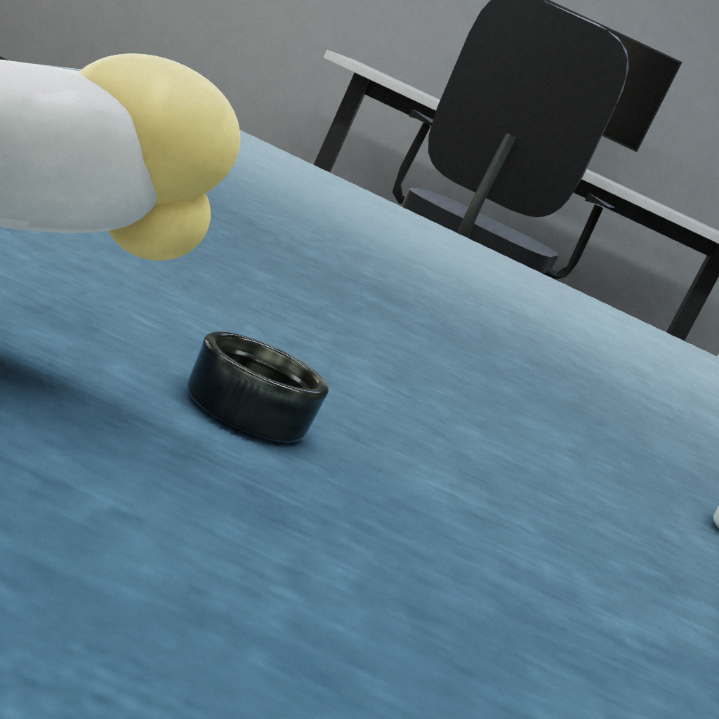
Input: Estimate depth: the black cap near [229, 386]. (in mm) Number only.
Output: 246
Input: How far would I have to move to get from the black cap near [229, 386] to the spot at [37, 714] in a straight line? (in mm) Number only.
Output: 117
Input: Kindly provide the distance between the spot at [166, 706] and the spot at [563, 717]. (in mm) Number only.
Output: 71
